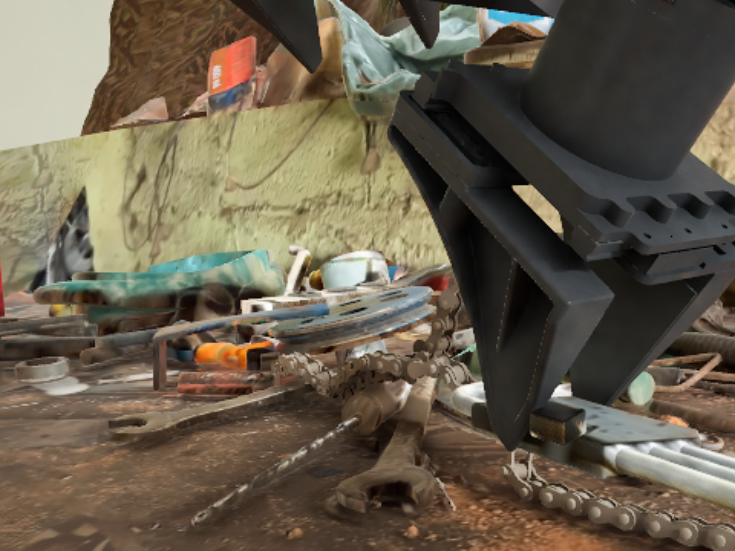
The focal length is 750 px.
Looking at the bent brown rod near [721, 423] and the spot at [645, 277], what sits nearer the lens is the spot at [645, 277].
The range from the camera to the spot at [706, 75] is 20.2cm.
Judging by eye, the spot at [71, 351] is 78.7cm from the camera.
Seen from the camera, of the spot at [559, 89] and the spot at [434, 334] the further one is the spot at [434, 334].
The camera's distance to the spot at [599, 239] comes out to 20.3cm.
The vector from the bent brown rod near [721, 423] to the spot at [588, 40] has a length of 31.2cm.
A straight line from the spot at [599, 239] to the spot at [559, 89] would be 4.8cm long.
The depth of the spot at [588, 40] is 20.8cm.
